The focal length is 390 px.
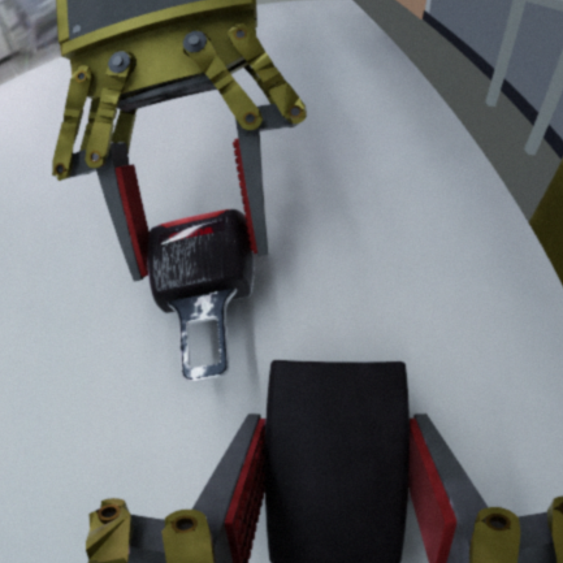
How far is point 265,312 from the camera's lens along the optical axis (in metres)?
0.206

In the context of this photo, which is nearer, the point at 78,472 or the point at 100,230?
the point at 78,472

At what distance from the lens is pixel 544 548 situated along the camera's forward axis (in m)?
0.057

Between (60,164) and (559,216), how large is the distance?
40.8cm

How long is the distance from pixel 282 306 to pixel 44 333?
15.3 centimetres

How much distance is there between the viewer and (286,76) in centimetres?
36.4

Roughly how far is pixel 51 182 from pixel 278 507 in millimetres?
333

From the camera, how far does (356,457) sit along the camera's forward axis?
113mm

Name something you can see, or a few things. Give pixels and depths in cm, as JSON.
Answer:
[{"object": "short buckle extender", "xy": [180, 264], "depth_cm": 17.8}, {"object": "black seat belt buckle", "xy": [320, 425], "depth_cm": 11.9}]

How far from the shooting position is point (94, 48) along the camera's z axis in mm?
148

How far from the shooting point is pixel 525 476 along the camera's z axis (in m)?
0.139

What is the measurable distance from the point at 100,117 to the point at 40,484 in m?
0.185

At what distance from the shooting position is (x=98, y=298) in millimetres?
225

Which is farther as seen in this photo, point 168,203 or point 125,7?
point 168,203

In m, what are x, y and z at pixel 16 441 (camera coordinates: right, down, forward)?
(-0.157, 0.084, 0.177)

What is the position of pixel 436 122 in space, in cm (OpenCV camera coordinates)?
(12.7, -14.0, 29.8)

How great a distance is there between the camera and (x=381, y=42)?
1.357ft

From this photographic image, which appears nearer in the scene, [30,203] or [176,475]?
[176,475]
